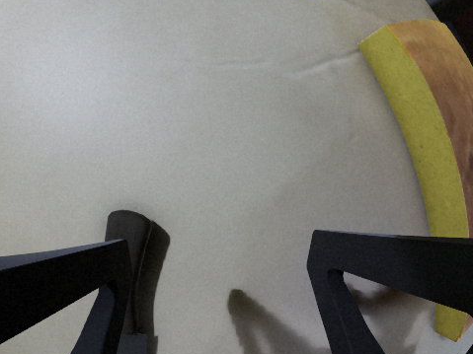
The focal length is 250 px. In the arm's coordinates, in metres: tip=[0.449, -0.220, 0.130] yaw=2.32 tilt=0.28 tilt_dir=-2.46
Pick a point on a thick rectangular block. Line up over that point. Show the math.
Thick rectangular block: pixel (434, 97)
Going straight down, the gripper lands at: (211, 228)
Gap right in the image: about 0.134 m
Gap up in the image: about 0.081 m
Image right, in the arm's axes = (cos(yaw), sin(yaw)) = (cos(2.32), sin(2.32)) = (-0.681, 0.732)
Image up, in the arm's axes = (-sin(yaw), cos(yaw)) = (-0.732, -0.681)
Move = gap right * image right + gap up * image up = 0.134 * (-0.681, 0.732) + 0.081 * (-0.732, -0.681) = (-0.151, 0.043) m
Goal = tip + move = (0.449, -0.220) + (-0.151, 0.043) = (0.298, -0.177) m
Distance to move = sqrt((-0.151)^2 + 0.043^2) = 0.157 m
Lined up already (within 0.02 m)? 0.157 >= 0.02, so no
